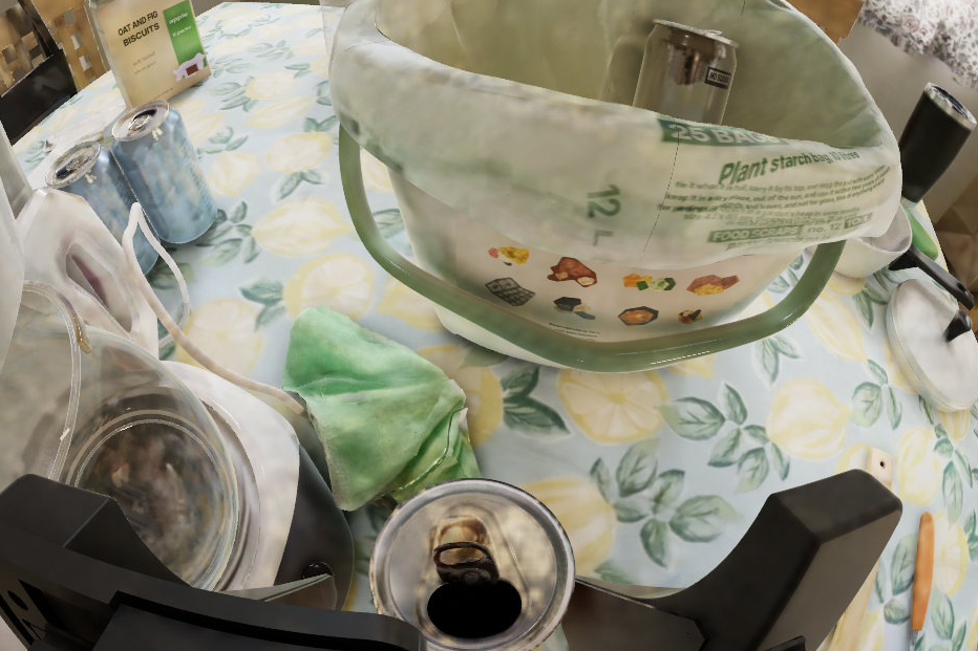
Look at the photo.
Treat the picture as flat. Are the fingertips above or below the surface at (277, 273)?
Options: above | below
below
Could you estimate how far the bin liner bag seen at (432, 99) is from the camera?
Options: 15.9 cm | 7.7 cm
15.9 cm
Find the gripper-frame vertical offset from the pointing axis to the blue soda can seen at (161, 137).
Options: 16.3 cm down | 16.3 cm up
16.3 cm up
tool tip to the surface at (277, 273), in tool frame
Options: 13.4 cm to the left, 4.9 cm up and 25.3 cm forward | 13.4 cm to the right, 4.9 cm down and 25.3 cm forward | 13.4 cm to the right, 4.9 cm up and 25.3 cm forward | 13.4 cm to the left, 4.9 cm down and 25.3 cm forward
13.4 cm to the left, 4.9 cm up and 25.3 cm forward
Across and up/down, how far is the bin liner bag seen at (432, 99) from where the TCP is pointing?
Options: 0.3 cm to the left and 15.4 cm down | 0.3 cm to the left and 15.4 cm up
0.3 cm to the left and 15.4 cm up
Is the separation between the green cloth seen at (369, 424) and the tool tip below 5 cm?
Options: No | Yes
No
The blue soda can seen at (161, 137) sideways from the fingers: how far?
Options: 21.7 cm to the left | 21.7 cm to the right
21.7 cm to the left
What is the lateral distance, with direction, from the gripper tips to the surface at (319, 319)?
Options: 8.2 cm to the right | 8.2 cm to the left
8.2 cm to the left
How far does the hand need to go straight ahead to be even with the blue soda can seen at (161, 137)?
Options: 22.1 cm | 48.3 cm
22.1 cm
